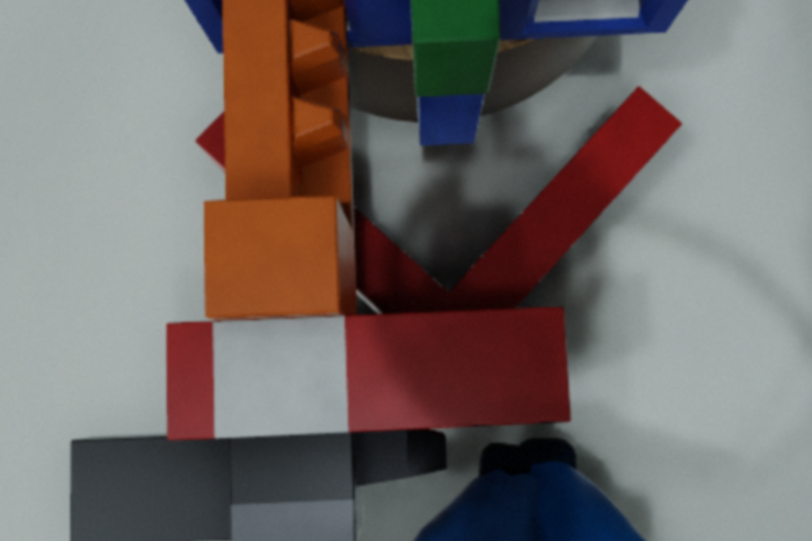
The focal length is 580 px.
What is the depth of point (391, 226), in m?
0.13
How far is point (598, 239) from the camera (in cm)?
13.0
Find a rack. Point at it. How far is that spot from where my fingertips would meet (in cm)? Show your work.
Where the fingertips would meet: pixel (444, 475), depth ≈ 11.0 cm
Rack: pixel (291, 188), depth ≈ 8.8 cm
Forward = object depth - fingertip depth = 8.8 - 11.0 = -2.2 cm
Right of the fingertips ≈ -2.4 cm
Down from the fingertips ≈ -4.8 cm
Distance = sqrt(forward^2 + right^2 + down^2) = sqrt((-2.2)^2 + (-2.4)^2 + (-4.8)^2) = 5.8 cm
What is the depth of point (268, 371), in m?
0.08
